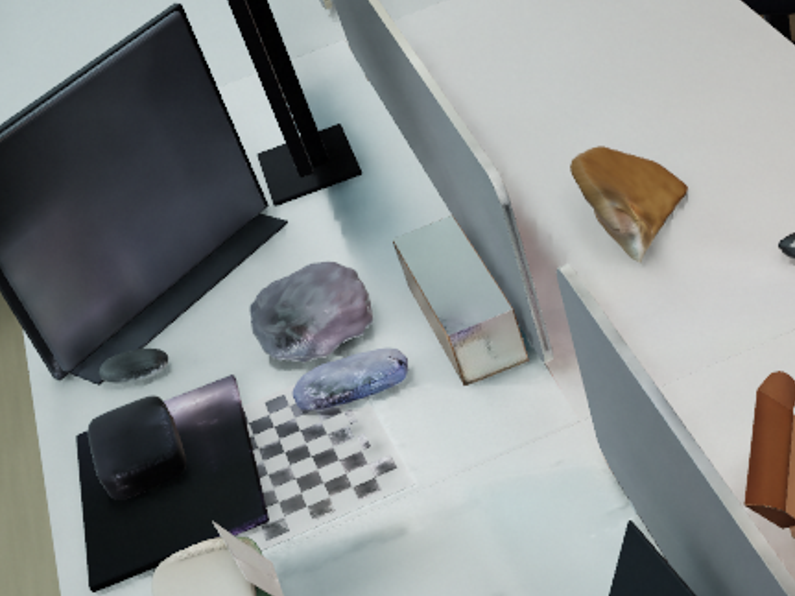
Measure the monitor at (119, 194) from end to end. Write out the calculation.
True span: about 41.7 cm
Opposite edges: (48, 91), (195, 302)
Span in pixels = sqrt((195 - 48)^2 + (302 - 91)^2) = 257 px
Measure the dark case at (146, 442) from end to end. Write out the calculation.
True span: about 12.5 cm
Opposite edges: (94, 464), (176, 431)
Span in pixels = sqrt((176 - 94)^2 + (464 - 431)^2) = 88 px
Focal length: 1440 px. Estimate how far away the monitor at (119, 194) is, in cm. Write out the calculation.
Depth = focal length * true span / span in pixels = 1440 * 41.7 / 257 = 233.6 cm
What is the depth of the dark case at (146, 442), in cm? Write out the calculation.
Depth = focal length * true span / span in pixels = 1440 * 12.5 / 88 = 204.5 cm
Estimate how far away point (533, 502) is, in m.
1.917
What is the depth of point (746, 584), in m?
1.406
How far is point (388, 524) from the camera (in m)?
1.946
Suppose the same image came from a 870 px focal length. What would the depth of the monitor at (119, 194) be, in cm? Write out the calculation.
Depth = focal length * true span / span in pixels = 870 * 41.7 / 257 = 141.2 cm
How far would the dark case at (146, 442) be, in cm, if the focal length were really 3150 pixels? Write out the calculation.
Depth = focal length * true span / span in pixels = 3150 * 12.5 / 88 = 447.4 cm
